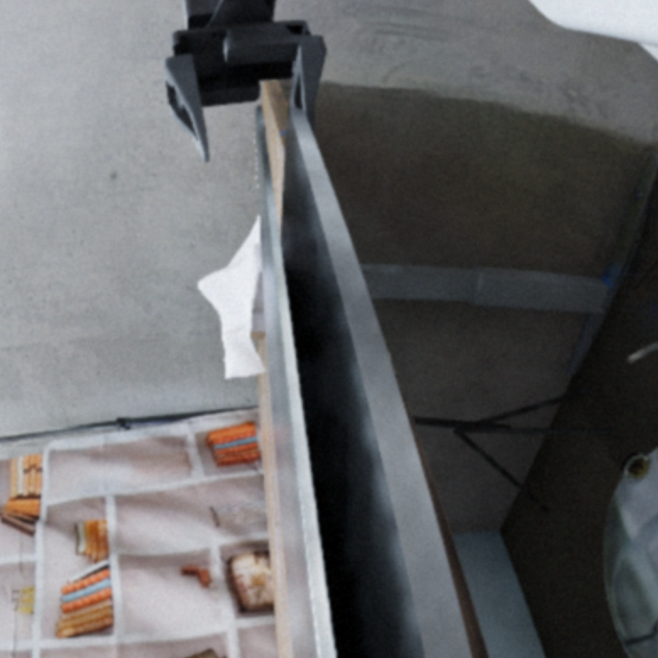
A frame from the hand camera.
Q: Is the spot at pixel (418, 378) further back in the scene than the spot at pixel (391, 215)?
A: yep
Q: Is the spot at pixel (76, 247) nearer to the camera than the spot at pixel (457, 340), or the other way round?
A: the spot at pixel (76, 247)
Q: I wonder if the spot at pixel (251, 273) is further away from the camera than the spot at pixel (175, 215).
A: nope
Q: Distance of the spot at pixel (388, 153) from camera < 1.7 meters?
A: yep
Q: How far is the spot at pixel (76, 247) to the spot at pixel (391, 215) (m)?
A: 0.67 meters
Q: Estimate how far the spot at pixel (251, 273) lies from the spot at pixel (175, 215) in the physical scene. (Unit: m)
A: 0.54 meters
